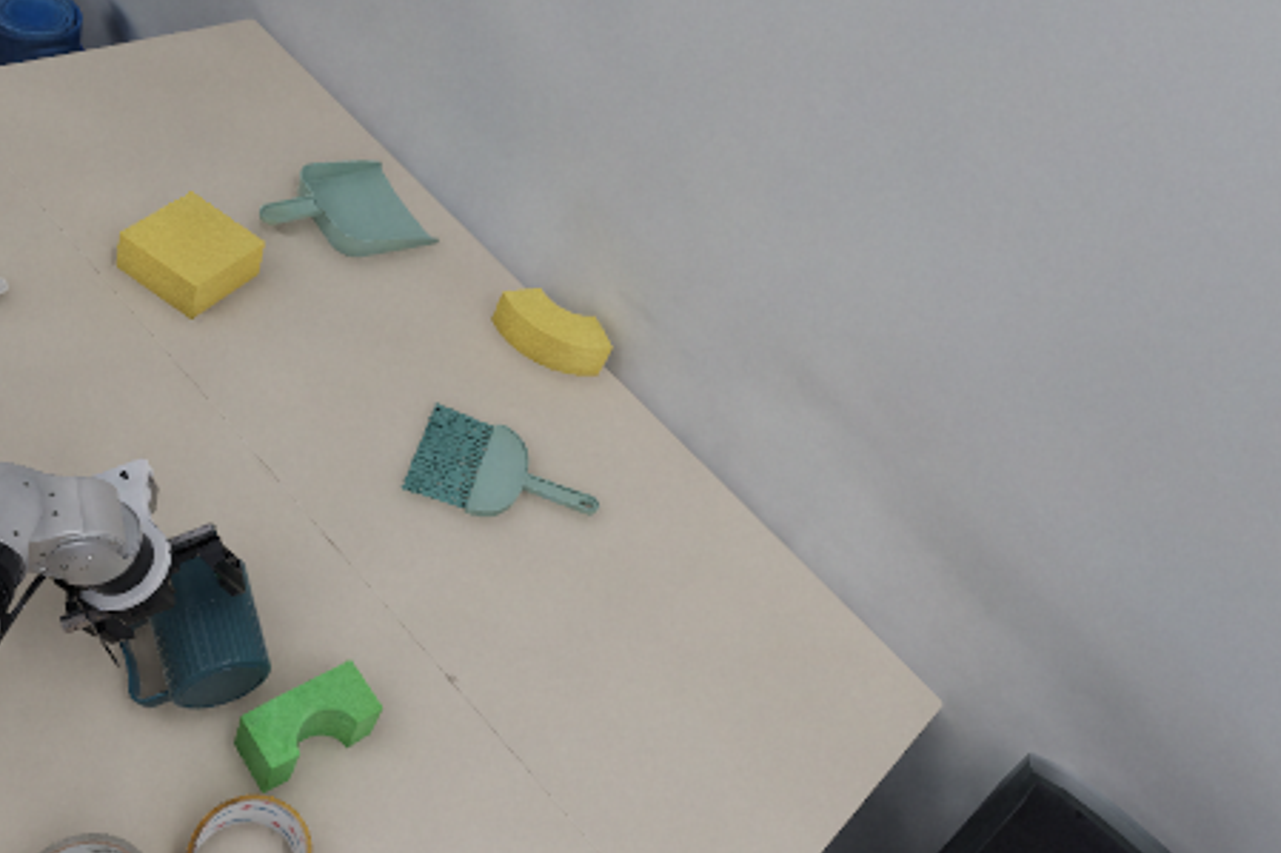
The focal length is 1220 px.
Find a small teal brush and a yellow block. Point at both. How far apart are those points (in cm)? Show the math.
Small teal brush: pixel (506, 446), depth: about 126.8 cm
Yellow block: pixel (172, 263), depth: about 121.3 cm
Gap across the image: about 37.5 cm
Depth gap = 126.8 - 121.3 = 5.5 cm
Distance = sqrt(gap across the image^2 + depth gap^2) = sqrt(37.5^2 + 5.5^2) = 37.9 cm
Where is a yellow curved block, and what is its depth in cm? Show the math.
Position in the image: (569, 340)
Edge pixels: (496, 304), (605, 359)
Size in the image = sqrt((605 - 496)^2 + (359 - 304)^2) = 122 px
Real size: about 13.8 cm
Depth = focal length * real size / size in the image = 1220 * 13.8 / 122 = 138.0 cm
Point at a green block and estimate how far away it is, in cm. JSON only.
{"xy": [283, 720], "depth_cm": 94.9}
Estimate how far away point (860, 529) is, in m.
1.260
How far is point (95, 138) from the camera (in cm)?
135.7
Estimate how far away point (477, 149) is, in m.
1.425
